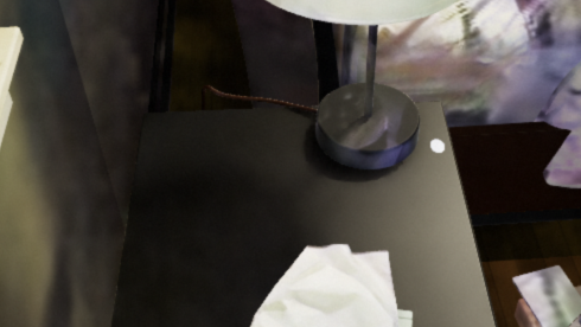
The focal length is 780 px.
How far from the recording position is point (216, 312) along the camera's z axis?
74.2 centimetres

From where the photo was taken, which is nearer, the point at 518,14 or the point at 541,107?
the point at 518,14

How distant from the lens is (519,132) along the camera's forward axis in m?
1.186

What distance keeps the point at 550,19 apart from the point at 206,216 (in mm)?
607

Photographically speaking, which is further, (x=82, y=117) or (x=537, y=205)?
(x=537, y=205)

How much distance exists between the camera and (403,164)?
870 mm

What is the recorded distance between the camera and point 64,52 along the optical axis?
1075 mm

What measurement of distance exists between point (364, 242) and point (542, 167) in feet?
1.837

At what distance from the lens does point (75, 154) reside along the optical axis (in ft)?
3.603

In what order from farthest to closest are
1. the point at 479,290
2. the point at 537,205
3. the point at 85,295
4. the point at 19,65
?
1. the point at 537,205
2. the point at 85,295
3. the point at 19,65
4. the point at 479,290

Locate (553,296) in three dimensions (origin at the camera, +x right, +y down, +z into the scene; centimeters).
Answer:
(23.0, 11.7, 68.0)

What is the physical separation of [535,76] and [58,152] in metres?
0.690

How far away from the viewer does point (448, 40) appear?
3.653 ft

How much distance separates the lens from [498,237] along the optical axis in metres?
1.627

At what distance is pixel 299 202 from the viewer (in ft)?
2.742

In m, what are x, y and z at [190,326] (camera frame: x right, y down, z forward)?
(-0.095, 0.154, 0.732)

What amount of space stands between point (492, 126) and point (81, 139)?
2.042ft

